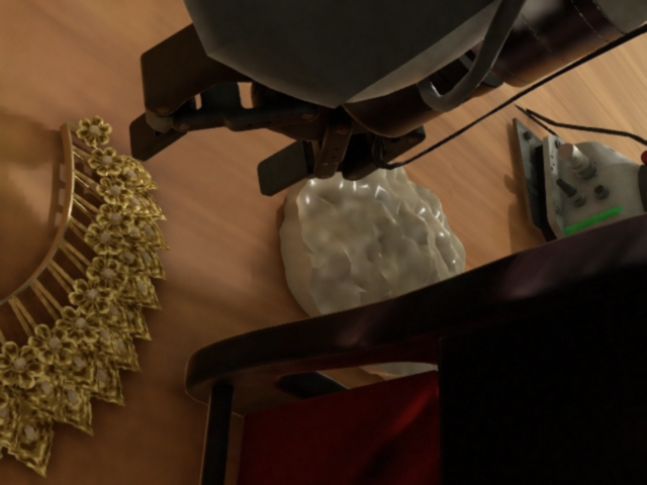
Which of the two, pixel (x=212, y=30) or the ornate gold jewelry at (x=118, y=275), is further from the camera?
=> ornate gold jewelry at (x=118, y=275)
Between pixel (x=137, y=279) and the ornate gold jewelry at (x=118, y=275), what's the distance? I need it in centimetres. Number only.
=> 2.2
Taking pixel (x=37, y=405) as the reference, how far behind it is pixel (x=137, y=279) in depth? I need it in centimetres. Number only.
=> 7.5
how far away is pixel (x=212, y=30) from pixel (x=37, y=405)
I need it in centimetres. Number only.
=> 25.7
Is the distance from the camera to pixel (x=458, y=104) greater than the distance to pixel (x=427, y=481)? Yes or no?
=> no
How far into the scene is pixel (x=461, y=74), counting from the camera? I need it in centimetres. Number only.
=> 29.6
